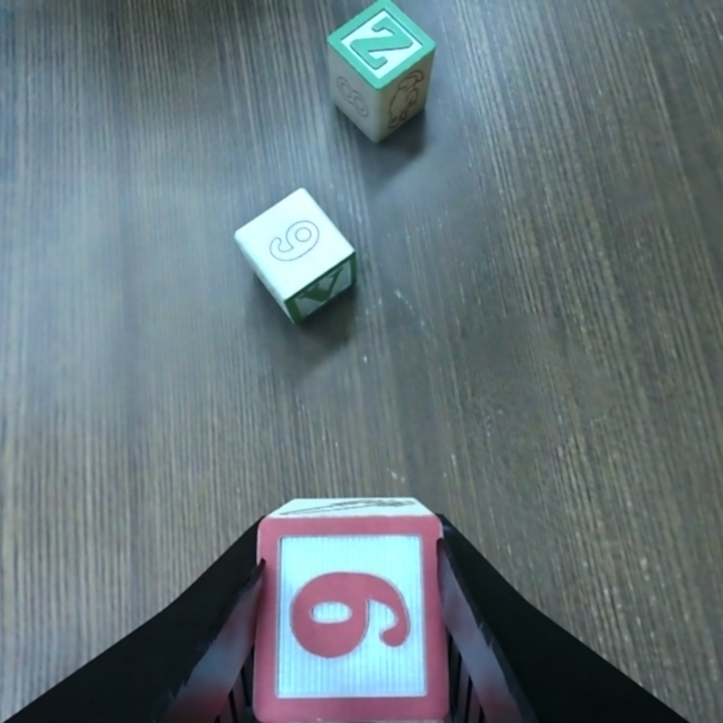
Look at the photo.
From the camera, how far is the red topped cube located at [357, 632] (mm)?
around 72 mm
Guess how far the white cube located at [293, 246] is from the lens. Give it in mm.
around 157 mm
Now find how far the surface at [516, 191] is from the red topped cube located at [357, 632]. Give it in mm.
around 178 mm
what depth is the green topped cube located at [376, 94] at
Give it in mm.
around 172 mm
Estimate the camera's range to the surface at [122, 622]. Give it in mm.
around 161 mm
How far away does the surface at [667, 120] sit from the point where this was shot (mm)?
around 201 mm
